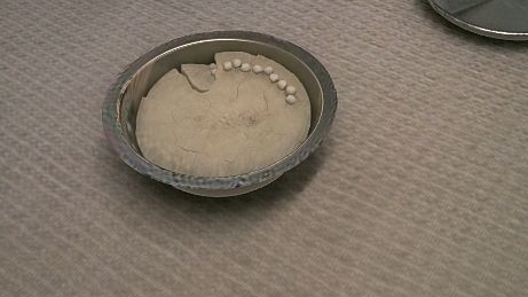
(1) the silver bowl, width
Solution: 13.6 cm.
